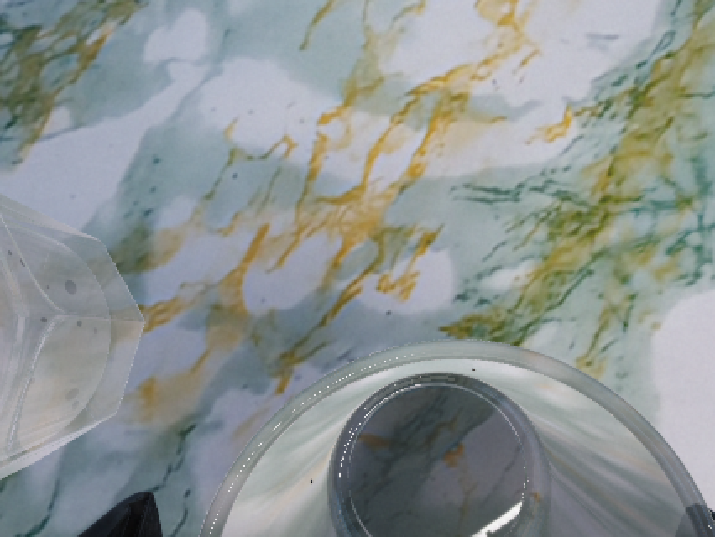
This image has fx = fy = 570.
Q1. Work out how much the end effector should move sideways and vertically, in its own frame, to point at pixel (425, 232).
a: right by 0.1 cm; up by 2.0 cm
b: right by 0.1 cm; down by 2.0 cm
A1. a

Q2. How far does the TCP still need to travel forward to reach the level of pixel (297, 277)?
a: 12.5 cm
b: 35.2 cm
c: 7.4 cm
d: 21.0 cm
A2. c

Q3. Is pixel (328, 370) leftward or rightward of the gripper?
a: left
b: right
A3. a

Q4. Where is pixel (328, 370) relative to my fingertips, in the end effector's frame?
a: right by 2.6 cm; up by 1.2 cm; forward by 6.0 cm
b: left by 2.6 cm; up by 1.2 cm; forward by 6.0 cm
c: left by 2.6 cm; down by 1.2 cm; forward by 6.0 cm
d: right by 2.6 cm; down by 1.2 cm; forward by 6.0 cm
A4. c

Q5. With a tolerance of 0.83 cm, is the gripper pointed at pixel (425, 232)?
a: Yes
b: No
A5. b

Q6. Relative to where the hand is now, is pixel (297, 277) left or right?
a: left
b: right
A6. a

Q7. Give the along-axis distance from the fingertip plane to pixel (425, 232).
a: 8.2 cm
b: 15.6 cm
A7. a

